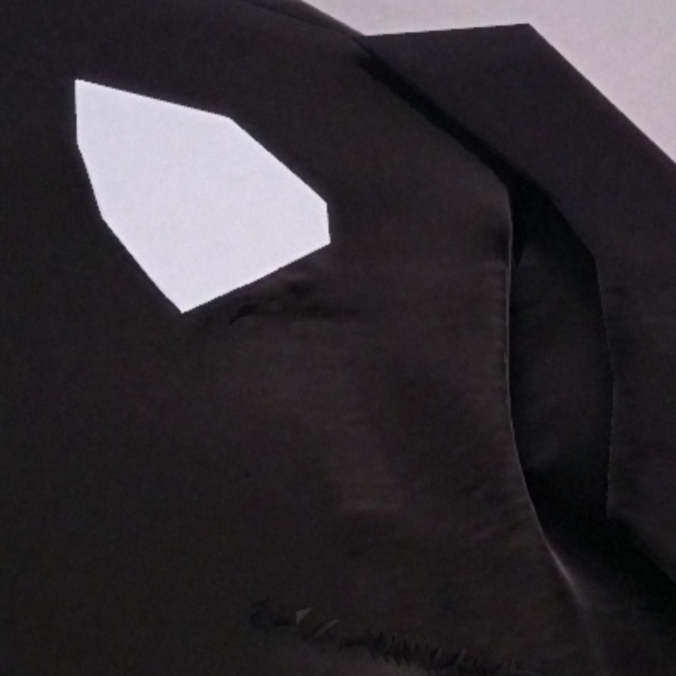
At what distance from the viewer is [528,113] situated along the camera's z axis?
0.916 m

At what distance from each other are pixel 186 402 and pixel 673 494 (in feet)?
0.347

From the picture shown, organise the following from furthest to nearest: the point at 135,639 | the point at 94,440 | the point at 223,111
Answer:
the point at 223,111 → the point at 94,440 → the point at 135,639

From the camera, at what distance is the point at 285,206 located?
0.867 m

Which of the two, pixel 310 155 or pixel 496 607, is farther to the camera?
pixel 310 155

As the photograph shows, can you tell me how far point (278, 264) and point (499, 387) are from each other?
0.066 meters

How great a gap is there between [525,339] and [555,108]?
0.291 feet

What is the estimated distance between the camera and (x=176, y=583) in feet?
2.412

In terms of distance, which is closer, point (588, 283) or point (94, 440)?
point (94, 440)

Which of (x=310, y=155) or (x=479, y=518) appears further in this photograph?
(x=310, y=155)

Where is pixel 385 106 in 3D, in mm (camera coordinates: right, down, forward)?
(12, -56, 934)

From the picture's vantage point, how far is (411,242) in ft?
2.833

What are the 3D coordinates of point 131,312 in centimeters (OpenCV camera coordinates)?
(-4.4, -0.5, 82.6)

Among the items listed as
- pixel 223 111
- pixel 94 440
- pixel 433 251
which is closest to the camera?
pixel 94 440

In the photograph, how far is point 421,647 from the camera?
723 millimetres

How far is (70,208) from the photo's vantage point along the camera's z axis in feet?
2.852

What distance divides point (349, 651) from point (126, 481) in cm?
6.8

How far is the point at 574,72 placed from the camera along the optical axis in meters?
0.944

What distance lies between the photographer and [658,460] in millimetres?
769

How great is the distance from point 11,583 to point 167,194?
0.523 feet

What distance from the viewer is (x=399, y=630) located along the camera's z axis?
726 mm

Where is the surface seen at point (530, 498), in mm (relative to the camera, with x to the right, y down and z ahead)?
(40, 33, 793)

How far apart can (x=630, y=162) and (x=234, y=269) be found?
0.359 feet
